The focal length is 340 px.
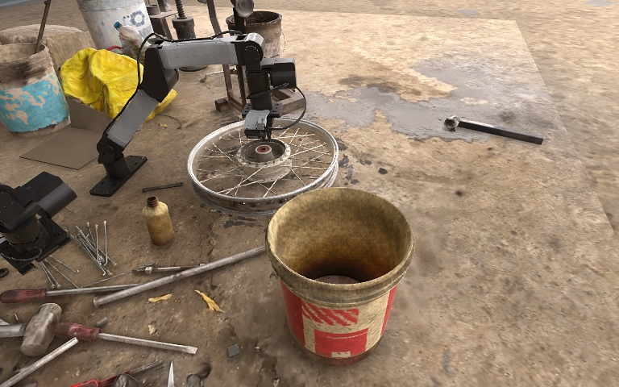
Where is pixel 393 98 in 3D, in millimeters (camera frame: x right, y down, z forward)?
(353, -397, 1447)

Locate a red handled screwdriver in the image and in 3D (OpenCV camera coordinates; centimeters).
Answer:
[36,294], at (-55.7, 20.7, 70.4)

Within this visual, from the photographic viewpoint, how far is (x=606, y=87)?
146.1 cm

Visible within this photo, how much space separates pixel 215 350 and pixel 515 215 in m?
0.767

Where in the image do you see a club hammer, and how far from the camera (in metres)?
(43, 325), 0.632 metres

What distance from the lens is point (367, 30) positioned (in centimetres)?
229.0

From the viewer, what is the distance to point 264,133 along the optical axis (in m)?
0.992

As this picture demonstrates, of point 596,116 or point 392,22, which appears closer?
point 596,116

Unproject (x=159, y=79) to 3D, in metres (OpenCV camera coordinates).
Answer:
(-0.360, -0.275, 0.831)

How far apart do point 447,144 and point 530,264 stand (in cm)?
50.4

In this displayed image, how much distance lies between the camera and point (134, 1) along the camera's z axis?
5.308 ft

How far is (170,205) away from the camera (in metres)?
0.951

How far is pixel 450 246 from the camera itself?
31.22 inches

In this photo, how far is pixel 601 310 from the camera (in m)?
0.660

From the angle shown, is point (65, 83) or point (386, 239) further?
point (65, 83)

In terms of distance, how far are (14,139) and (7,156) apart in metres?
0.121

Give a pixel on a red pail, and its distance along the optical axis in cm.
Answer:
[361,263], 67.2 cm

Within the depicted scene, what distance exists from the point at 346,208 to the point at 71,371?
0.559 metres

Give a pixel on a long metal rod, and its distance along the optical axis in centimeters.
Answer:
[253,252], 76.8 centimeters

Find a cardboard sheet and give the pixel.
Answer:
(91, 122)

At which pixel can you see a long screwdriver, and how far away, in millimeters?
(88, 334), 632 millimeters

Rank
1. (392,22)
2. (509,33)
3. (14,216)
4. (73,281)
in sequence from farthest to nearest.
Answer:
(392,22), (509,33), (73,281), (14,216)

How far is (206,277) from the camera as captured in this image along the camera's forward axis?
2.453ft
